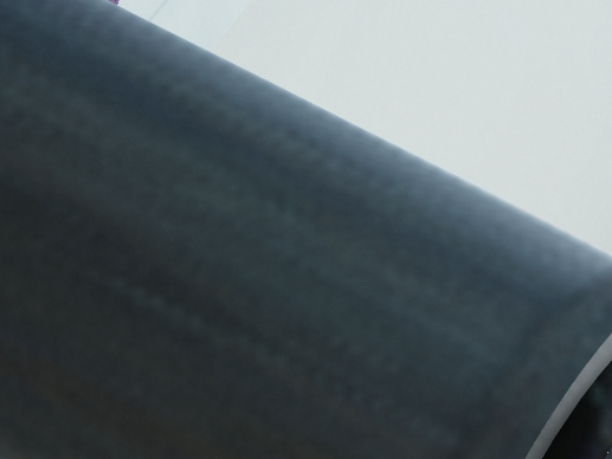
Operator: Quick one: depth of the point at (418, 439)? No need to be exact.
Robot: 0.45 metres.
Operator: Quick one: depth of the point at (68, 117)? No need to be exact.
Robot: 0.52 metres.
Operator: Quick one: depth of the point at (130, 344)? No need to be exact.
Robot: 0.49 metres.
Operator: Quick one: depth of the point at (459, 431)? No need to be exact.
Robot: 0.45 metres.
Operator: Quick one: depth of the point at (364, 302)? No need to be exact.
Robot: 0.47 metres.
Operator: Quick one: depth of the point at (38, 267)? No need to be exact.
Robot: 0.50 metres.
